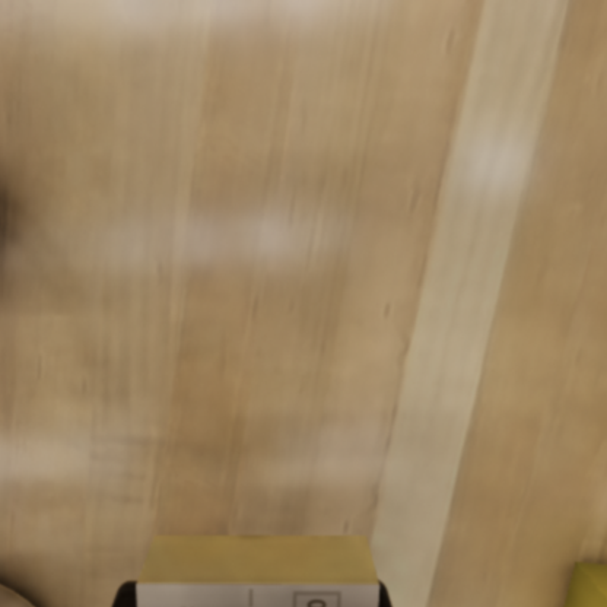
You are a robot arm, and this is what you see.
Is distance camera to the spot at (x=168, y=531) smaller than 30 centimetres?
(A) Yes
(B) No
A
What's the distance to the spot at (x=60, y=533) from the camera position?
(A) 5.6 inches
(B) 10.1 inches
A
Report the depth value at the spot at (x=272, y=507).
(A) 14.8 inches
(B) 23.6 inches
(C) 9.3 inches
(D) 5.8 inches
D
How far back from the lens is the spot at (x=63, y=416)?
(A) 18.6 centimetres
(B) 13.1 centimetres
B
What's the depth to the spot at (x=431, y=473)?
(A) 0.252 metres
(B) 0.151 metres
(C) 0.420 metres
B
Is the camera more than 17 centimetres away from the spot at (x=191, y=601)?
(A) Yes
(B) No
B
